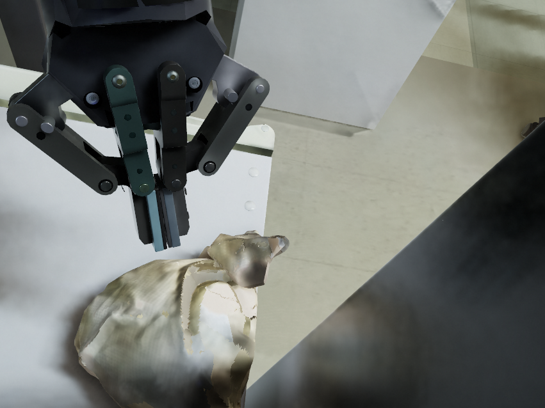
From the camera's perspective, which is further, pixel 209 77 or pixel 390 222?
pixel 390 222

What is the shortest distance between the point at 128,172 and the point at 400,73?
125.4 centimetres

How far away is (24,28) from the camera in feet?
3.425

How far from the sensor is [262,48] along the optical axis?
1364 millimetres

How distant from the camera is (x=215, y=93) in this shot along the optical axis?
10.76 inches

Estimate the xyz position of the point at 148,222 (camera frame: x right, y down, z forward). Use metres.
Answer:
(-0.068, 0.010, 0.287)

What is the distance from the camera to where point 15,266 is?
1.362 feet

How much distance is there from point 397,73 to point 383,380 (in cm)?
131.6

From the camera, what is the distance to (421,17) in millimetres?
1226

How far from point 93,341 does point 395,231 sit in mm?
1222

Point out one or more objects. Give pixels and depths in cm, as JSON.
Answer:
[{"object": "crumpled bag", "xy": [193, 332], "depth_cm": 35.5}]

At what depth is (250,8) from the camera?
1.254 meters

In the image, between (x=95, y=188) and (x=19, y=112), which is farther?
(x=95, y=188)

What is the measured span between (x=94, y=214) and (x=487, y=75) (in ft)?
5.762

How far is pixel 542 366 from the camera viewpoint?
0.106m

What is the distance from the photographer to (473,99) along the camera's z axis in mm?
1787

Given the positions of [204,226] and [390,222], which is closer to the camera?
[204,226]

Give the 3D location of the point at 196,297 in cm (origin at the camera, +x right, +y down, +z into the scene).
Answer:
(-5.4, 6.7, 37.4)
